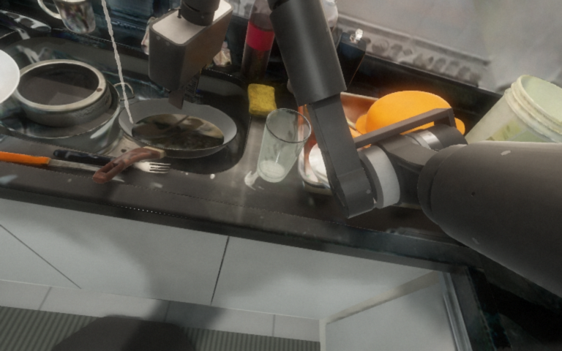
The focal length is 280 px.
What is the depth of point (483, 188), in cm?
16.6
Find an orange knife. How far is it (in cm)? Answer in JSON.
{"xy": [20, 158], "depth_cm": 43.4}
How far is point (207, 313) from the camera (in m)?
1.152
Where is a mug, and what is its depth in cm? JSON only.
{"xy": [72, 13], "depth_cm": 60.0}
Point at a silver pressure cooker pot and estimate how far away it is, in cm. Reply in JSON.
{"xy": [68, 99], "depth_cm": 59.2}
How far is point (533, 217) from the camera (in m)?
0.133
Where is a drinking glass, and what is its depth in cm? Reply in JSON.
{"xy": [292, 132], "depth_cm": 50.9}
